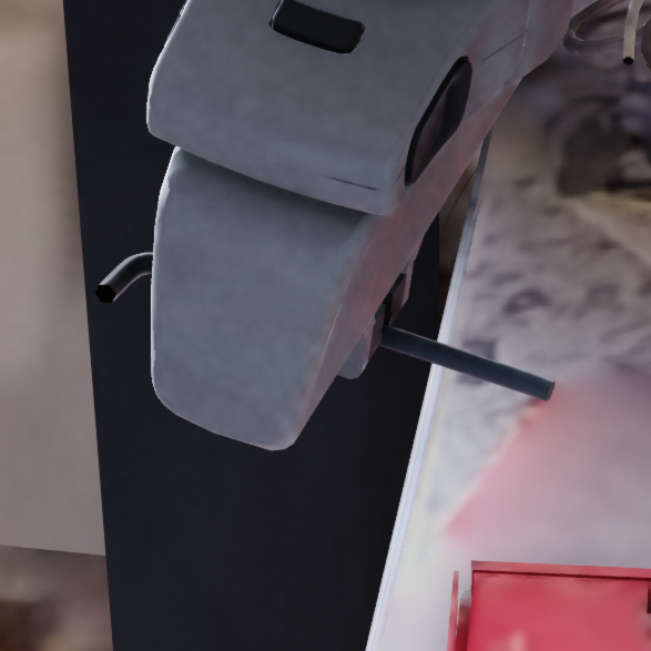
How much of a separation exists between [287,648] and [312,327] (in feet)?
2.228

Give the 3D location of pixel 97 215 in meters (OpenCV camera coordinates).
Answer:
(-0.089, -0.043, 1.346)

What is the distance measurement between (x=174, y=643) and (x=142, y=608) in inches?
0.97

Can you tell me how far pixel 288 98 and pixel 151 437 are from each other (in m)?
0.622

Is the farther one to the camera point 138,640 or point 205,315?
point 138,640

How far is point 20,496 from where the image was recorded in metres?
1.921

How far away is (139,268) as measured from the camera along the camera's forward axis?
961 mm

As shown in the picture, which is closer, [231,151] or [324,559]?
[231,151]

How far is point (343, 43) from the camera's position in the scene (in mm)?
807

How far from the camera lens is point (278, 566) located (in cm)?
145.7

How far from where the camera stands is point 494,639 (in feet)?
3.434

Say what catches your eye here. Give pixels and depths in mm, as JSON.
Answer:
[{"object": "long dark bar", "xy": [542, 387], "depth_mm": 937}]

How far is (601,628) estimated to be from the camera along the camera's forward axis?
105.0cm

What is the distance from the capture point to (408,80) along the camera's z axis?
2.636 ft

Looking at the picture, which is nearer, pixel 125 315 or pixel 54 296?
pixel 125 315

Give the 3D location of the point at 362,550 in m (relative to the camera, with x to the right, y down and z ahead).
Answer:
(0.015, 0.095, 1.455)

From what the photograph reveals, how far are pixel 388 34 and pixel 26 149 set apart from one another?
38.75 inches

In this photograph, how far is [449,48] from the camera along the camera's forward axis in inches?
31.81
